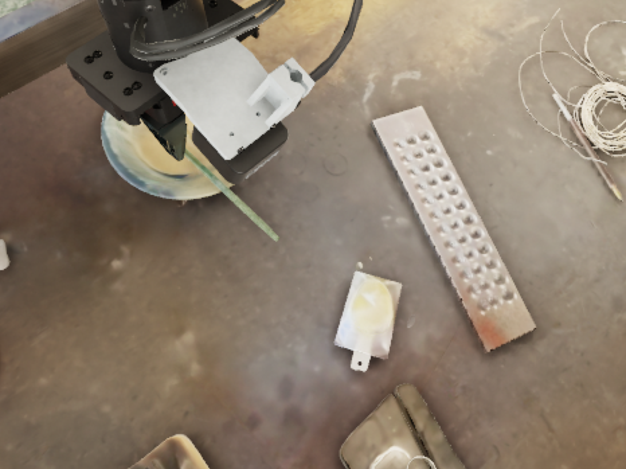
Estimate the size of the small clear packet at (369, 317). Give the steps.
Real size ≈ 6.9 cm
Edge pixels: (355, 369), (380, 278)
Apparent size = √((380 − 355)² + (369 − 278)²) = 94 px
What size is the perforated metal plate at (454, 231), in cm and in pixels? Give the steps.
Real size ≈ 20.3 cm
Edge pixels: (396, 113), (510, 341)
Apparent size = √((510 − 396)² + (341 − 113)²) = 255 px
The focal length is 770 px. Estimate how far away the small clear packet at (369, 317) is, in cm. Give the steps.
Depth = focal length × real size / apparent size = 770 × 6.9 / 94 = 56.5 cm
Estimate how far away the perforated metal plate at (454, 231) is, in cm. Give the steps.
Depth = focal length × real size / apparent size = 770 × 20.3 / 255 = 61.3 cm
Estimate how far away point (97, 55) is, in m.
0.454
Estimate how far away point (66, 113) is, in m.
0.596
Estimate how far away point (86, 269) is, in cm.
54.2
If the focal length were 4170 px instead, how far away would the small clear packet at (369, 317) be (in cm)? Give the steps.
Depth = focal length × real size / apparent size = 4170 × 6.9 / 94 = 306.1 cm
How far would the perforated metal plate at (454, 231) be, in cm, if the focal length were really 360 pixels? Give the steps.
Depth = focal length × real size / apparent size = 360 × 20.3 / 255 = 28.7 cm
